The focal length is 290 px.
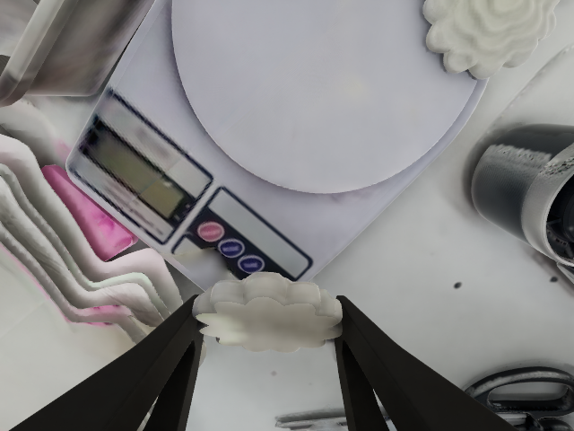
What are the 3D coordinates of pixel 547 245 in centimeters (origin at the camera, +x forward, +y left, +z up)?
(12.0, -10.7, -1.2)

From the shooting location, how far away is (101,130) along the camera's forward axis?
0.509 ft

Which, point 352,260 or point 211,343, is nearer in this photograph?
point 352,260

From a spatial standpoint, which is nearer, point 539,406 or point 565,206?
point 565,206

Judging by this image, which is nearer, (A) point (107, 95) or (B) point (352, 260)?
(A) point (107, 95)

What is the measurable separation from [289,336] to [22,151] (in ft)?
0.60

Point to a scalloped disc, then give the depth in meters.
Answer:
[311,311], 0.082 meters

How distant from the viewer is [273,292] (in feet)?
0.25

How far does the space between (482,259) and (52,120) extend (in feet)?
0.91

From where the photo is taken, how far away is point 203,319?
8.8 cm

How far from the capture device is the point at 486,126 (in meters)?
0.16

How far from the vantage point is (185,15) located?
12.4 centimetres

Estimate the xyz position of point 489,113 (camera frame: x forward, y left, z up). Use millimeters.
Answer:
(158, -110, 55)

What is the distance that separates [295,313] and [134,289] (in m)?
0.12

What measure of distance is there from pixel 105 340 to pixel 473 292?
21.8cm

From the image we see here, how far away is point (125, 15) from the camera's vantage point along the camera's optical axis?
14.4cm

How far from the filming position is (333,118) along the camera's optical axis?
0.13 m

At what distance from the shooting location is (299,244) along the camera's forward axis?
0.525 feet
